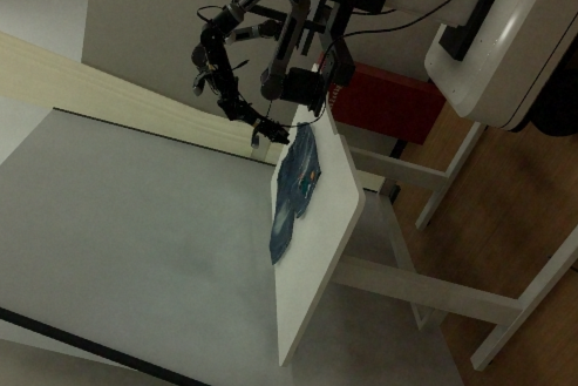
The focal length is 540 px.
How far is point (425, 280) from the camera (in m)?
1.633
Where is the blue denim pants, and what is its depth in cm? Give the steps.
Location: (300, 163)
Edges: (269, 247), (314, 135)
Size in the image = √((314 - 269)² + (247 - 135)²) = 121 px
Physical size ≈ 44.6 cm
Depth = focal length × physical size / size in the image = 540 × 44.6 / 121 = 199.0 cm
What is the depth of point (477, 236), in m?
2.063
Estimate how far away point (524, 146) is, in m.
1.919
